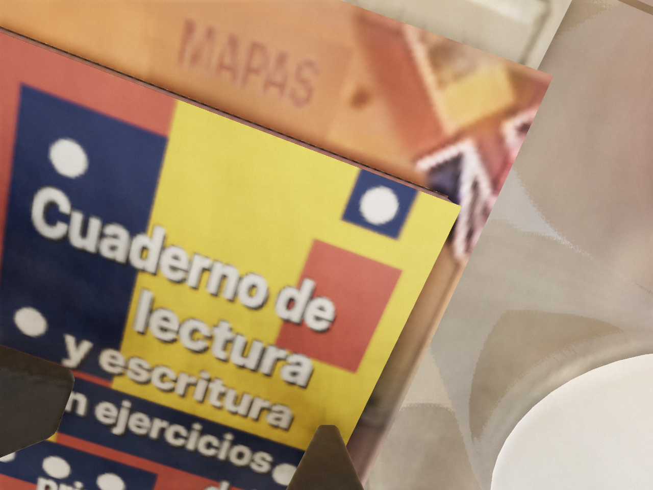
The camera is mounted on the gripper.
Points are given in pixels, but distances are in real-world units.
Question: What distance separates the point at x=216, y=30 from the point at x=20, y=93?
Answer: Roughly 0.043m.

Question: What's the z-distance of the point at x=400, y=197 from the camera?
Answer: Roughly 0.087m.

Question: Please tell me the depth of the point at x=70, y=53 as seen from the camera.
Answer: Roughly 0.092m.

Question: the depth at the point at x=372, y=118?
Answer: Roughly 0.095m.

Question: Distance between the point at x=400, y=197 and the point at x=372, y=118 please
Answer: Roughly 0.021m.

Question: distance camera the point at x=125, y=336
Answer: Roughly 0.101m.

